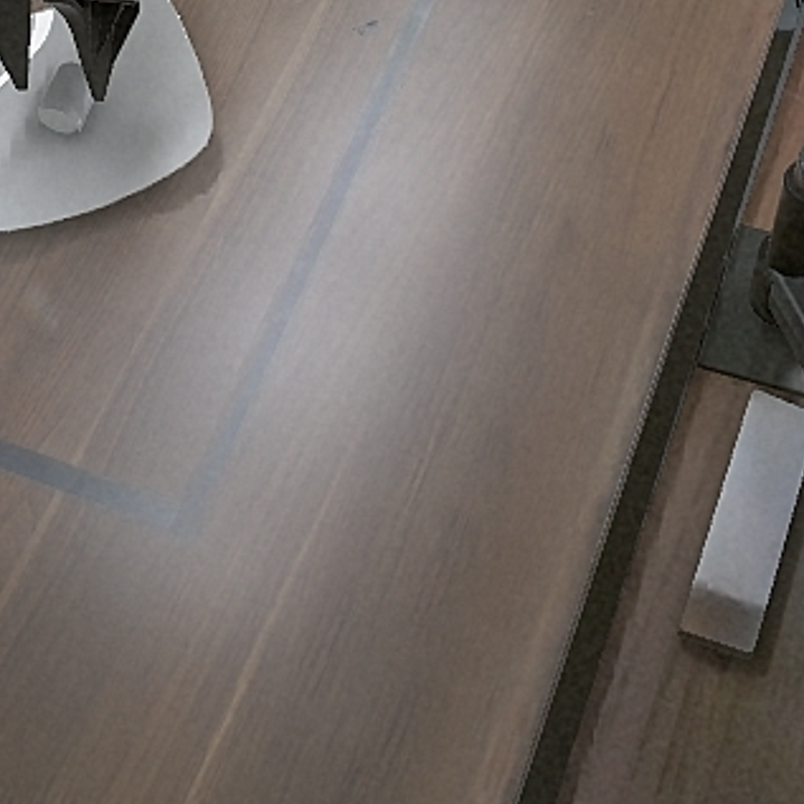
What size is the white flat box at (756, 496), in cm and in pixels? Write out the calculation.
Actual span ≈ 17.3 cm
Edges: (713, 648), (784, 401)
Span in pixels = √((784 − 713)² + (648 − 401)²) = 257 px
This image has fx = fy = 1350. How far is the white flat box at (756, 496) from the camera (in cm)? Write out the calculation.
Distance = focal length × actual span / span in pixels = 1350 × 17.3 / 257 = 90.9 cm
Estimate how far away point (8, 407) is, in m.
0.950
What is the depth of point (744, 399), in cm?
93.3
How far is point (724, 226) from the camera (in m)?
1.932
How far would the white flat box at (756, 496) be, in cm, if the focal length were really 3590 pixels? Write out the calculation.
Distance = focal length × actual span / span in pixels = 3590 × 17.3 / 257 = 241.7 cm
